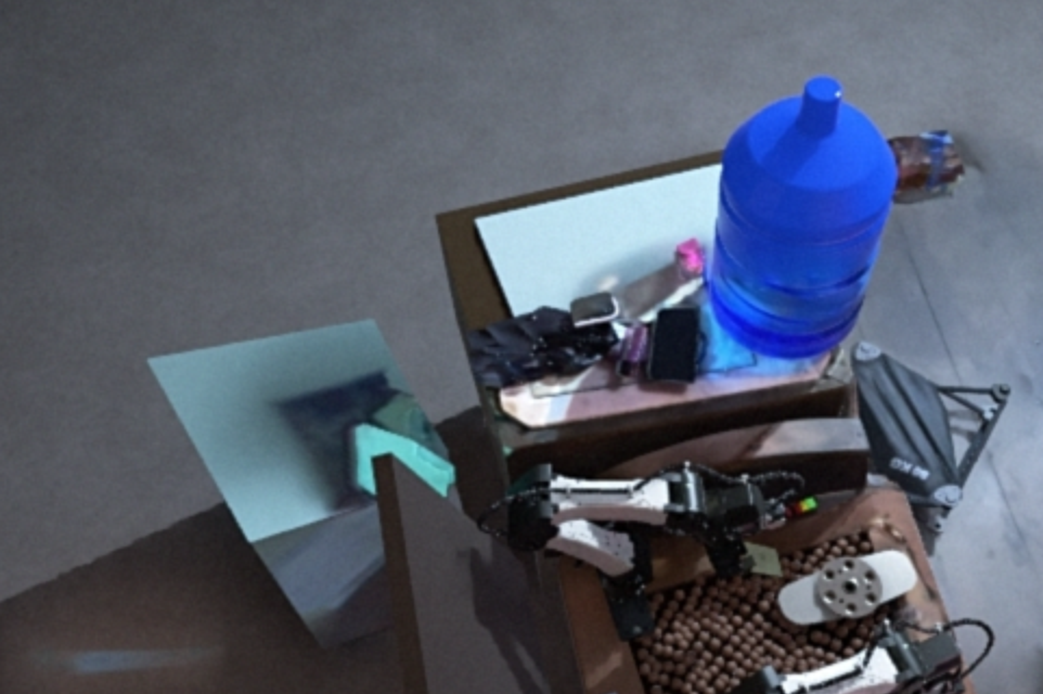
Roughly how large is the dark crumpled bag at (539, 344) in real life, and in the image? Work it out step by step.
Real size ≈ 25.9 cm
Endpoints: (470, 358), (615, 329)
Apparent size = √((615 - 470)² + (358 - 329)²) = 148 px
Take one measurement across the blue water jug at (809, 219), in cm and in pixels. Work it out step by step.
Real size ≈ 25.9 cm
Endpoints: (718, 198), (880, 236)
Apparent size = √((880 - 718)² + (236 - 198)²) = 166 px
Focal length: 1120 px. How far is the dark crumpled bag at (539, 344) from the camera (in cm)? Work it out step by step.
Distance from the camera = focal length × real size / apparent size = 1120 × 25.9 / 148 = 196.0 cm
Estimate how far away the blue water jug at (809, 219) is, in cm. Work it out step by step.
Distance from the camera = focal length × real size / apparent size = 1120 × 25.9 / 166 = 174.7 cm
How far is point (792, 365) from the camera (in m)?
1.967
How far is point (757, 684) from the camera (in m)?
1.490
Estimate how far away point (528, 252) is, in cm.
208.2
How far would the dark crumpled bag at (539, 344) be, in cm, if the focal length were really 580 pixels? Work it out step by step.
Distance from the camera = focal length × real size / apparent size = 580 × 25.9 / 148 = 101.5 cm
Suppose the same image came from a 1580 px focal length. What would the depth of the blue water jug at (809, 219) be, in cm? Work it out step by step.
Distance from the camera = focal length × real size / apparent size = 1580 × 25.9 / 166 = 246.5 cm
